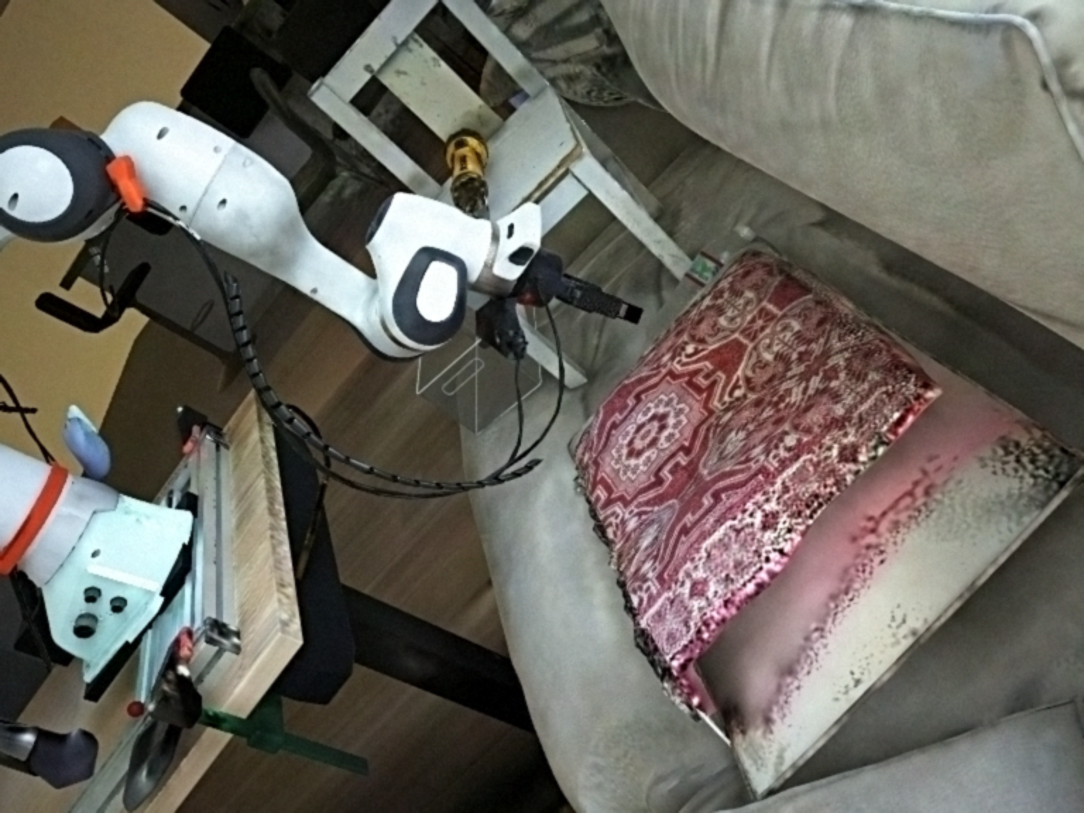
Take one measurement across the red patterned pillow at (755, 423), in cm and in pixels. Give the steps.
True span ≈ 39.1 cm
Endpoints: (633, 625), (836, 290)
Apparent span = √((836 - 633)² + (625 - 290)²) = 392 px
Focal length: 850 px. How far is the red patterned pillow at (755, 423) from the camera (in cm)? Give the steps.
Depth = focal length × true span / apparent span = 850 × 39.1 / 392 = 84.8 cm
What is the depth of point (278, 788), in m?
2.187
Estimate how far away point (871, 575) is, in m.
0.694
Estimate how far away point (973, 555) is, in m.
0.660
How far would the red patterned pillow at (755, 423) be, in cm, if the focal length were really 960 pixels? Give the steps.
Depth = focal length × true span / apparent span = 960 × 39.1 / 392 = 95.8 cm
